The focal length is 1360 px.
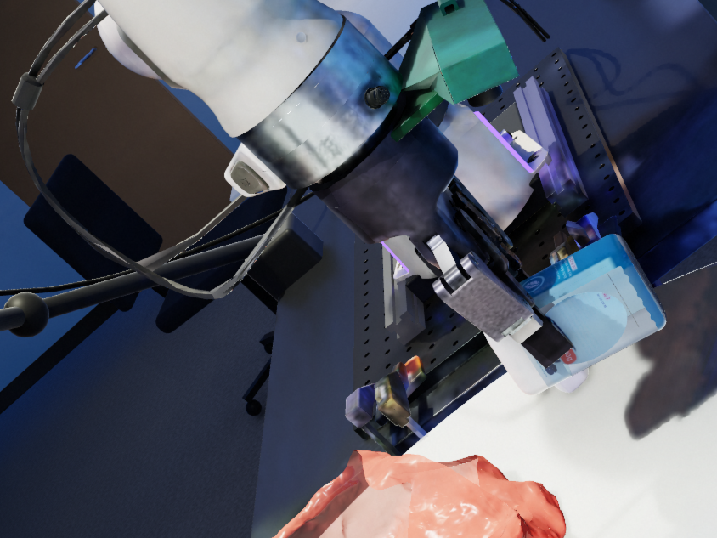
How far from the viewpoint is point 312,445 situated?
1256 mm

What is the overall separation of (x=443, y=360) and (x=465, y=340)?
2.5cm

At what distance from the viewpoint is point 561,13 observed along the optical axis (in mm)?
1617

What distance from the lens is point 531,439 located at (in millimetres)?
968

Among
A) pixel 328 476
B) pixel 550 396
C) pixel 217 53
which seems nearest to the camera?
pixel 217 53

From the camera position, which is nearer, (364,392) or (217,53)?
(217,53)

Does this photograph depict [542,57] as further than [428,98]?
Yes

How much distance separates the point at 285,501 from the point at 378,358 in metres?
0.156

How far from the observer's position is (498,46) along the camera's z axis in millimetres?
683

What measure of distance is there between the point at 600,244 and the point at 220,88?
244 millimetres

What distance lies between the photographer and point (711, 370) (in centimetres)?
86.6

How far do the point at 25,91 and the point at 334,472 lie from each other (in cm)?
47.2

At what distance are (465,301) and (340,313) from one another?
719mm

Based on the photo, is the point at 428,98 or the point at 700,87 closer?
the point at 428,98

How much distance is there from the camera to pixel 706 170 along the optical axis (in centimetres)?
108.1

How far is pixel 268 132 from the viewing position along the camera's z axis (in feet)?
2.348

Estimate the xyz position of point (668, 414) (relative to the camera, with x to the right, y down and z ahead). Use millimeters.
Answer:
(197, 93, 869)

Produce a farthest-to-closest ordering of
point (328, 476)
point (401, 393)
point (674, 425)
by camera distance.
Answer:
1. point (328, 476)
2. point (401, 393)
3. point (674, 425)

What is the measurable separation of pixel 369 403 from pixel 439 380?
0.246ft

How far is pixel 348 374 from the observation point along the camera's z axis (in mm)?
1313

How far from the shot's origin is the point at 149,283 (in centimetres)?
151.9

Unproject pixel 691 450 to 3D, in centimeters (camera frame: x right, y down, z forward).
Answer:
(20.2, 11.0, 82.5)

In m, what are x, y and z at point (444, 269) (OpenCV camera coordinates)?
(0.046, 0.000, 0.734)
